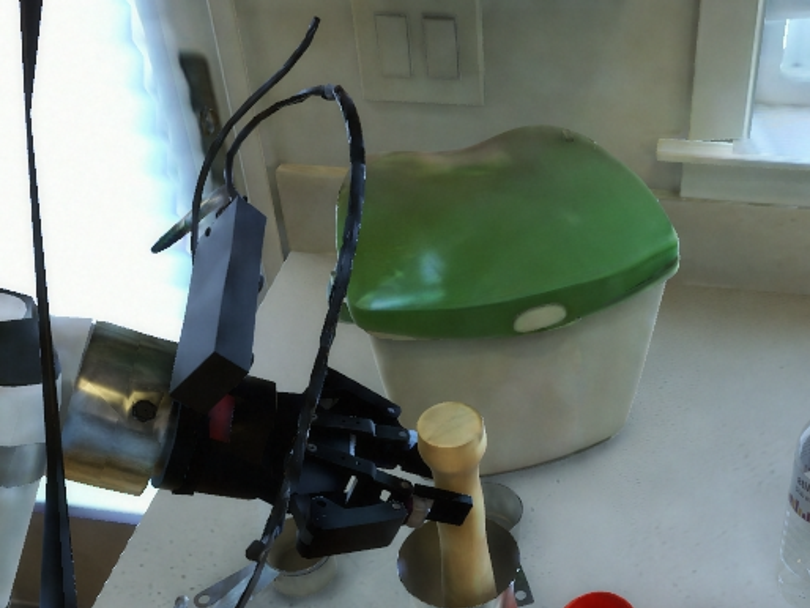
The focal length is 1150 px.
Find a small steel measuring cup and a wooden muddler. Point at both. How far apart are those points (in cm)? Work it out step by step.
Small steel measuring cup: pixel (320, 580), depth ~ 91.7 cm
Wooden muddler: pixel (442, 437), depth ~ 64.8 cm
Difference across the image ~ 17.0 cm
Depth difference = 91.7 - 64.8 = 26.9 cm
Total distance = sqrt(difference across the image**2 + depth difference**2) = sqrt(17.0**2 + 26.9**2) = 31.8 cm
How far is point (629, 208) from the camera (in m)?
0.932
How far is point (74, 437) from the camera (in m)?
0.579
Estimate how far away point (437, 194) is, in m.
0.928
